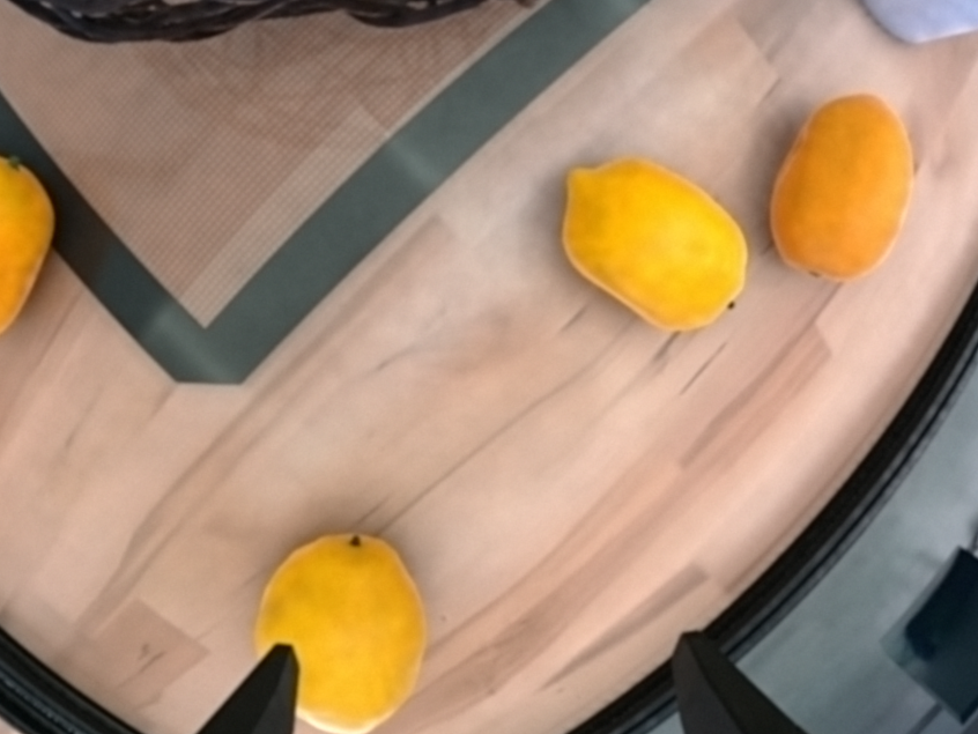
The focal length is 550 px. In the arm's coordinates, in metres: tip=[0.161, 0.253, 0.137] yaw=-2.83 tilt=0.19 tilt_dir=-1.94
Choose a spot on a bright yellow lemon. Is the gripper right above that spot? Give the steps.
Bright yellow lemon: at (354, 662)
Spot straight below the gripper: (439, 454)
Offset right in the picture ≈ -0.034 m
Offset up in the picture ≈ -0.050 m
Picture right, in the arm's axes = (cos(yaw), sin(yaw)) = (cos(-2.83), sin(-2.83)) = (-0.952, -0.307)
Picture up, in the arm's axes = (-sin(yaw), cos(yaw)) = (0.307, -0.952)
Move = offset right * picture right + offset up * picture up = -0.034 * (-0.952, -0.307) + (-0.050) * (0.307, -0.952) = (0.017, 0.058) m
Target = tip + move = (0.161, 0.253) + (0.017, 0.058) = (0.178, 0.311) m
Length of the move = sqrt(0.017^2 + 0.058^2) = 0.060 m
Lined up (within 0.02 m)? 0.060 >= 0.02, so no
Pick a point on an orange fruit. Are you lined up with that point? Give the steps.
Orange fruit: at (829, 168)
Spot straight below the gripper: (439, 454)
Offset right in the picture ≈ 0.135 m
Offset up in the picture ≈ 0.113 m
Picture right, in the arm's axes = (cos(yaw), sin(yaw)) = (cos(-2.83), sin(-2.83)) = (-0.952, -0.307)
Picture up, in the arm's axes = (-sin(yaw), cos(yaw)) = (0.307, -0.952)
Move = offset right * picture right + offset up * picture up = 0.135 * (-0.952, -0.307) + 0.113 * (0.307, -0.952) = (-0.094, -0.149) m
Target = tip + move = (0.161, 0.253) + (-0.094, -0.149) = (0.067, 0.104) m
Length of the move = sqrt((-0.094)^2 + (-0.149)^2) = 0.176 m
Lined up (within 0.02 m)? 0.176 >= 0.02, so no
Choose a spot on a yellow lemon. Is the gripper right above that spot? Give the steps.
Yellow lemon: at (660, 241)
Spot straight below the gripper: (439, 454)
Offset right in the picture ≈ 0.060 m
Offset up in the picture ≈ 0.084 m
Picture right, in the arm's axes = (cos(yaw), sin(yaw)) = (cos(-2.83), sin(-2.83)) = (-0.952, -0.307)
Picture up, in the arm's axes = (-sin(yaw), cos(yaw)) = (0.307, -0.952)
Move = offset right * picture right + offset up * picture up = 0.060 * (-0.952, -0.307) + 0.084 * (0.307, -0.952) = (-0.031, -0.098) m
Target = tip + move = (0.161, 0.253) + (-0.031, -0.098) = (0.130, 0.155) m
Length of the move = sqrt((-0.031)^2 + (-0.098)^2) = 0.103 m
Lined up (within 0.02 m)? 0.103 >= 0.02, so no
